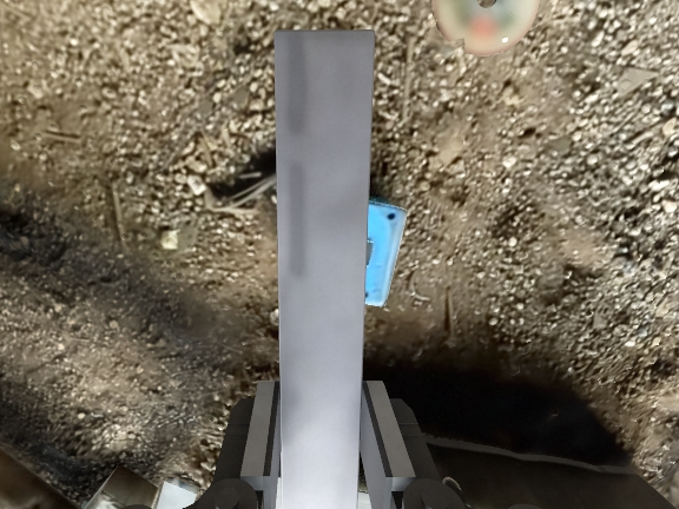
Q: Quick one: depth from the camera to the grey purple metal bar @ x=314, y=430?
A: Looking through the camera, the grey purple metal bar @ x=314, y=430 is about 11.8 centimetres away.
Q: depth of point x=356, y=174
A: The estimated depth of point x=356, y=174 from the camera is 10.2 centimetres.
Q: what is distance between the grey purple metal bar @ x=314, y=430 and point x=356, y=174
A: Straight-line distance, the grey purple metal bar @ x=314, y=430 to point x=356, y=174: 7.7 centimetres.
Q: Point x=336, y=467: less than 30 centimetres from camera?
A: yep
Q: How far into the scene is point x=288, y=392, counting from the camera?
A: The camera is separated from point x=288, y=392 by 11.4 centimetres.
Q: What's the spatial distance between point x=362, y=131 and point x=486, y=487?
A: The straight-line distance between point x=362, y=131 and point x=486, y=487 is 24.6 centimetres.
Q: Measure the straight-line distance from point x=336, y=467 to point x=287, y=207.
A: The Euclidean distance from point x=336, y=467 to point x=287, y=207 measures 8.2 centimetres.
